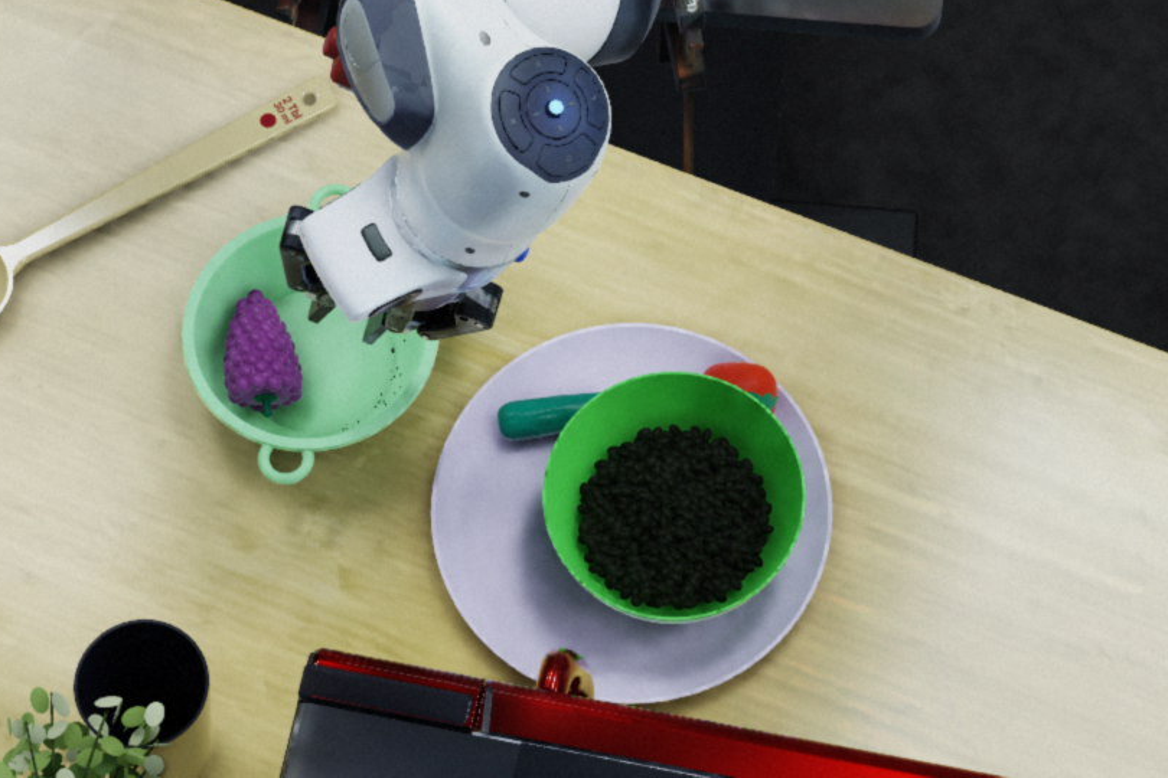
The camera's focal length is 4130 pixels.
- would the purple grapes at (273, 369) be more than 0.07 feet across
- Yep
